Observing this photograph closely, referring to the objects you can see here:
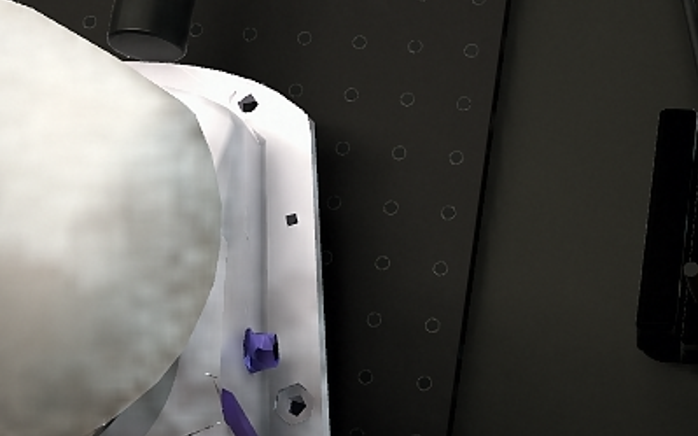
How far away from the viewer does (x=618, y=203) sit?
0.930m

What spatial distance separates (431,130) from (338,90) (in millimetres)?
47

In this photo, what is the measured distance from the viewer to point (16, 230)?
494 mm

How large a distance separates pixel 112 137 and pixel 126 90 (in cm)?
2.0

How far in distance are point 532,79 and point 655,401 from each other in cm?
15.6

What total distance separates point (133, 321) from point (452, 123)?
1.451 feet

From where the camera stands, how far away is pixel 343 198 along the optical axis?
3.079 ft

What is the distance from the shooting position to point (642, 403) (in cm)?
90.0

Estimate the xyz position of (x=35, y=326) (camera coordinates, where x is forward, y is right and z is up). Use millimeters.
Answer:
(500, -73, -25)

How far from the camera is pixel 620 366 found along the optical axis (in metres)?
0.907

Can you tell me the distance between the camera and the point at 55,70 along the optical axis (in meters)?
0.516

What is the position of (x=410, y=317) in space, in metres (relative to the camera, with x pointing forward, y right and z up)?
(0.916, 0.026, -0.043)

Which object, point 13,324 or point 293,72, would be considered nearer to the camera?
point 13,324

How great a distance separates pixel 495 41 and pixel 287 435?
0.689 feet

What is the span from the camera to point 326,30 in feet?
3.169

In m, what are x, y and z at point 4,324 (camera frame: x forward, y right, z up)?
(0.498, -0.080, -0.025)

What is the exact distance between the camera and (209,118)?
84.3cm

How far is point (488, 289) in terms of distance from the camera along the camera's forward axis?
3.043 feet

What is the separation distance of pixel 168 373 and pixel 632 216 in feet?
0.836
